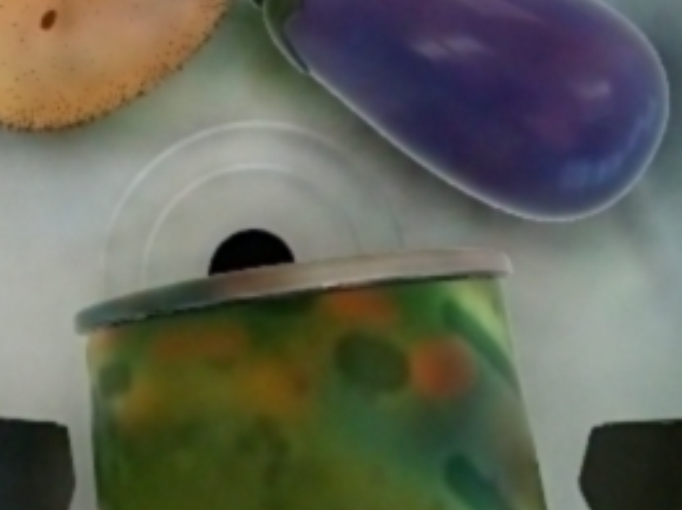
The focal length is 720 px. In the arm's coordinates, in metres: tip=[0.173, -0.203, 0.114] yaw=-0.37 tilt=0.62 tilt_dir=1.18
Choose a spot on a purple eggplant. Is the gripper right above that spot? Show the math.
Purple eggplant: pixel (519, 53)
Spot straight below the gripper: (310, 430)
Error right in the image ~ 0.031 m
Error up in the image ~ 0.059 m
Image right, in the arm's axes = (cos(yaw), sin(yaw)) = (cos(-0.37), sin(-0.37)) = (0.932, -0.362)
Image up, in the arm's axes = (-sin(yaw), cos(yaw)) = (0.362, 0.932)
Move = error right * image right + error up * image up = 0.031 * (0.932, -0.362) + 0.059 * (0.362, 0.932) = (0.050, 0.044) m
Target = tip + move = (0.173, -0.203) + (0.050, 0.044) = (0.223, -0.159) m
Distance to move = sqrt(0.050**2 + 0.044**2) = 0.067 m
Lined up (within 0.02 m)? 0.067 >= 0.02, so no
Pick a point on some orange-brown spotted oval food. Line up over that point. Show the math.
Orange-brown spotted oval food: pixel (22, 16)
Spot straight below the gripper: (310, 430)
Error right in the image ~ -0.048 m
Error up in the image ~ 0.068 m
Image right, in the arm's axes = (cos(yaw), sin(yaw)) = (cos(-0.37), sin(-0.37)) = (0.932, -0.362)
Image up, in the arm's axes = (-sin(yaw), cos(yaw)) = (0.362, 0.932)
Move = error right * image right + error up * image up = -0.048 * (0.932, -0.362) + 0.068 * (0.362, 0.932) = (-0.020, 0.081) m
Target = tip + move = (0.173, -0.203) + (-0.020, 0.081) = (0.153, -0.122) m
Distance to move = sqrt((-0.020)**2 + 0.081**2) = 0.083 m
Lined up to begin with (within 0.02 m)? 0.083 >= 0.02, so no
